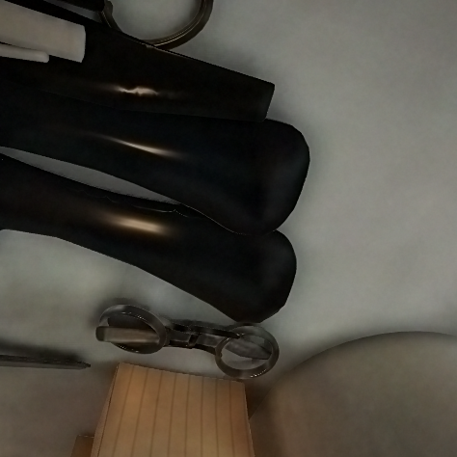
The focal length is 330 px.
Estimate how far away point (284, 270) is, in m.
0.11
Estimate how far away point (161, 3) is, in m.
0.08
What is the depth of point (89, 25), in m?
0.07
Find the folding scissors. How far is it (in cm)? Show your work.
Position in the image: (191, 336)
Endpoints: (96, 326), (278, 358)
Apparent size = √((278 - 96)² + (358 - 326)²) = 185 px
Actual size ≈ 7.6 cm
Depth = focal length · actual size / apparent size = 330 · 7.6 / 185 = 13.6 cm
